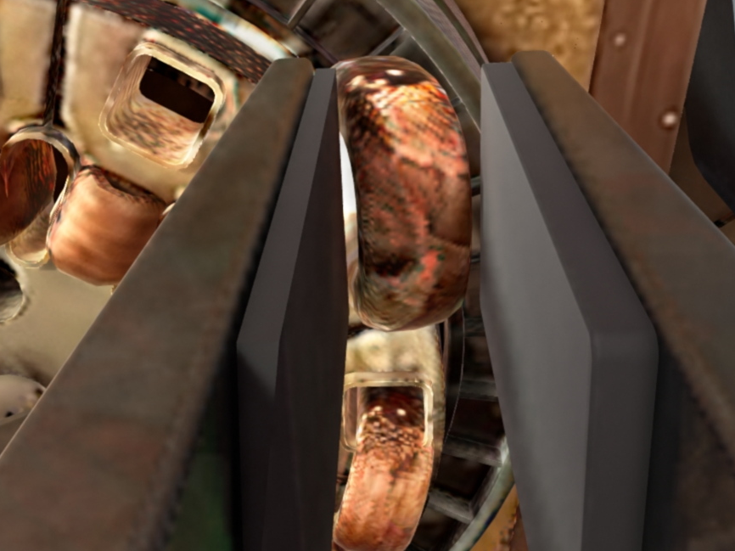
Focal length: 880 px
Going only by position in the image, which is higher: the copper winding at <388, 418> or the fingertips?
the fingertips

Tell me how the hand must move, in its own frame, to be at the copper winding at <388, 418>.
0.3 centimeters to the left, 5.5 centimeters down and 3.4 centimeters forward

